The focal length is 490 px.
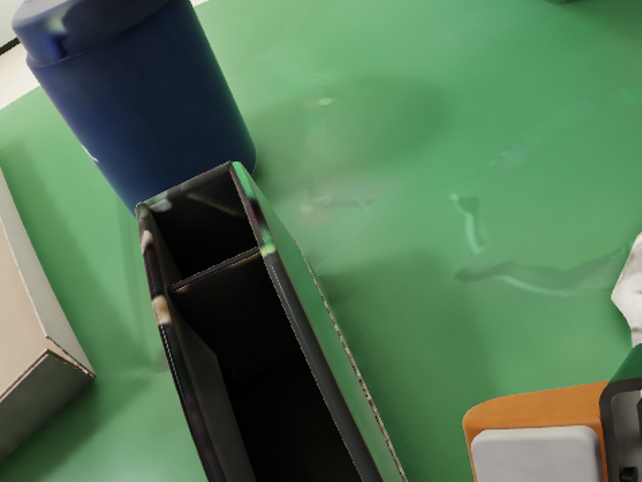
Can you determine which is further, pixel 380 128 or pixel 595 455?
pixel 380 128

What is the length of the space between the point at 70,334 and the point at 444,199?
203 millimetres

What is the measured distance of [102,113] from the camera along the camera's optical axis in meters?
0.195

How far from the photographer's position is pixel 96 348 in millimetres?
228

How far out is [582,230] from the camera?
20.9cm

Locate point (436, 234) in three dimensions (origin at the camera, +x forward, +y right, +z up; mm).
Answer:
(226, 54, 3)

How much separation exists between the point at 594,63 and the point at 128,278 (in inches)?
12.71

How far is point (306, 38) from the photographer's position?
36.5 cm

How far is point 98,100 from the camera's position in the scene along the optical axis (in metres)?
0.189

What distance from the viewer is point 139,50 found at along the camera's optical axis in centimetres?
18.2

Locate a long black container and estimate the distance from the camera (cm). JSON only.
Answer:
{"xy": [213, 232], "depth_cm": 17.9}

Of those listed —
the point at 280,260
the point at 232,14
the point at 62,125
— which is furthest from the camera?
the point at 232,14

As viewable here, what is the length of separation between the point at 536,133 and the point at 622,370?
21.6cm

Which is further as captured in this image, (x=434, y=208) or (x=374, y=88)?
(x=374, y=88)

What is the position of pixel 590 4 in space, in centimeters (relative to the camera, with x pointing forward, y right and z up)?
(32.7, 22.1, 19.5)

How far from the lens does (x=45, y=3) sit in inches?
6.52

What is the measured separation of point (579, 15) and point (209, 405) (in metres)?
0.375

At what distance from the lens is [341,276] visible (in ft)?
0.733
